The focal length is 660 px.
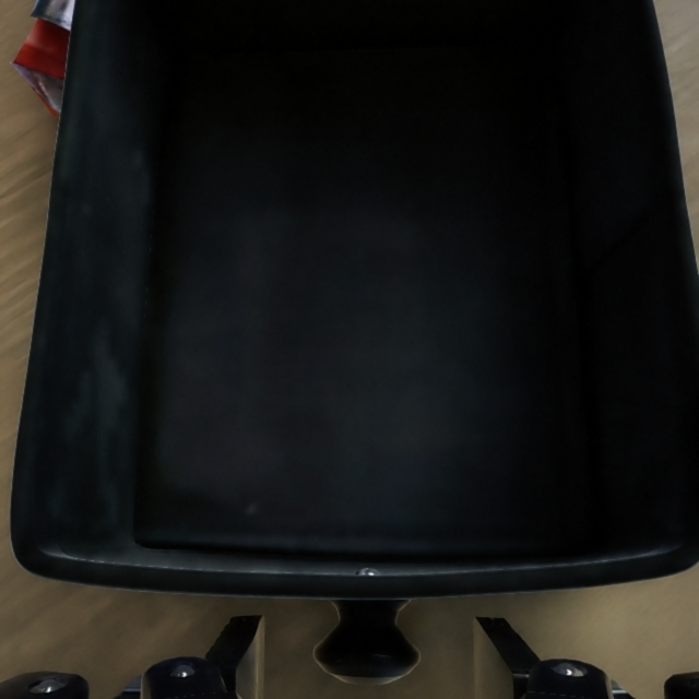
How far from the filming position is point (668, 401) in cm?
14.3

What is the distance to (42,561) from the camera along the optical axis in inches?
4.84

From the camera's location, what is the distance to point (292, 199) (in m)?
0.206

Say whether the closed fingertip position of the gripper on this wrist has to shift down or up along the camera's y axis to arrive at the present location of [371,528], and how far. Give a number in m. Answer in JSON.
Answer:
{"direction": "up", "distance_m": 0.020}

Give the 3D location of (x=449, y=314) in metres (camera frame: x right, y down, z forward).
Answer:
(0.029, -0.010, 0.193)

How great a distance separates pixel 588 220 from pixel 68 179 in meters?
0.139

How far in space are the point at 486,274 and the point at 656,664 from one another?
11.8 centimetres

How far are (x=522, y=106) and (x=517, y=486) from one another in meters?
0.119

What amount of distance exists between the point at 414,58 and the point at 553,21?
0.145 feet

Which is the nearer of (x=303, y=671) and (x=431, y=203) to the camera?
(x=303, y=671)

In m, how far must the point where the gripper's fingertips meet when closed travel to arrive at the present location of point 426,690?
0.044

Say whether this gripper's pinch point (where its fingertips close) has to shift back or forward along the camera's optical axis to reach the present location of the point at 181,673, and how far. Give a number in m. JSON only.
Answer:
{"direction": "back", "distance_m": 0.046}

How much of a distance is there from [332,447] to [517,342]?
61 mm

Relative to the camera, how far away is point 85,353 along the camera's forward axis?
0.511 feet

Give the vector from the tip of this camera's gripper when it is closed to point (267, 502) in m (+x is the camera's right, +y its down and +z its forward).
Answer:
(-0.027, -0.026, 0.037)

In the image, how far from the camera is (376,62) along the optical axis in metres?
0.217

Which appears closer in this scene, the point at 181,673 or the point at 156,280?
the point at 181,673

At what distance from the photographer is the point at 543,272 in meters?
0.195

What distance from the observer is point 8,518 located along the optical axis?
0.629 ft

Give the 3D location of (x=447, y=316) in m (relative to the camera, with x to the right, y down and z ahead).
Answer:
(0.029, -0.010, 0.193)

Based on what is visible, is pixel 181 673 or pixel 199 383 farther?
pixel 199 383

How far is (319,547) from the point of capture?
179 mm

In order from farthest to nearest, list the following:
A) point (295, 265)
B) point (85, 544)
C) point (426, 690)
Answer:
point (295, 265) > point (426, 690) > point (85, 544)

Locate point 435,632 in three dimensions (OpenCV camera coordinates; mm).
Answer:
(24, 79, 183)

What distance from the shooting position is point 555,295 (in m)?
0.192

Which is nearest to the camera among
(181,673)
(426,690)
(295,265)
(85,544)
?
(181,673)

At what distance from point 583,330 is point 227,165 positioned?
0.123 m
